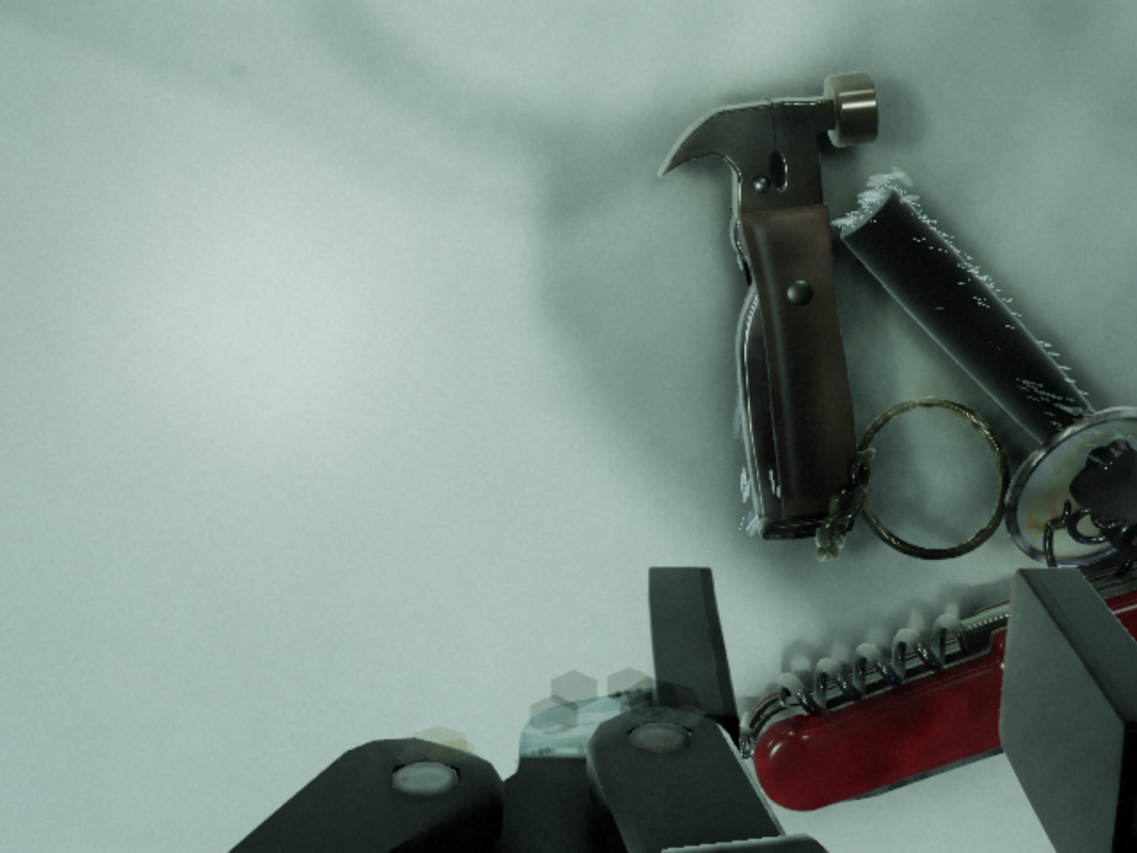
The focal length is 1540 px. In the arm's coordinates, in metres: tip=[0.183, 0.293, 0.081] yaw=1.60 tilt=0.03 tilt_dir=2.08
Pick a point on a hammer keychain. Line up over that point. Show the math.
Hammer keychain: pixel (775, 173)
Spot straight below the gripper: (768, 462)
Error right in the image ≈ -0.001 m
Error up in the image ≈ 0.045 m
Image right, in the arm's axes = (cos(yaw), sin(yaw)) = (cos(1.60), sin(1.60)) = (-0.029, 1.000)
Image up, in the arm's axes = (-sin(yaw), cos(yaw)) = (-1.000, -0.029)
Move = error right · image right + error up · image up = -0.001 · (-0.029, 1.000) + 0.045 · (-1.000, -0.029) = (-0.045, -0.002) m
Target = tip + move = (0.183, 0.293) + (-0.045, -0.002) = (0.138, 0.291) m
Distance to move = √((-0.045)² + (-0.002)²) = 0.045 m
Lined up before moving (within 0.02 m)? 0.045 ≥ 0.02, so no
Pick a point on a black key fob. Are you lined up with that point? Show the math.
Black key fob: pixel (1086, 459)
Spot straight below the gripper: (768, 462)
Error right in the image ≈ 0.050 m
Error up in the image ≈ 0.001 m
Image right, in the arm's axes = (cos(yaw), sin(yaw)) = (cos(1.60), sin(1.60)) = (-0.029, 1.000)
Image up, in the arm's axes = (-sin(yaw), cos(yaw)) = (-1.000, -0.029)
Move = error right · image right + error up · image up = 0.050 · (-0.029, 1.000) + 0.001 · (-1.000, -0.029) = (-0.002, 0.050) m
Target = tip + move = (0.183, 0.293) + (-0.002, 0.050) = (0.181, 0.343) m
Distance to move = √((-0.002)² + 0.050²) = 0.050 m
Lined up (within 0.02 m)? 0.050 ≥ 0.02, so no
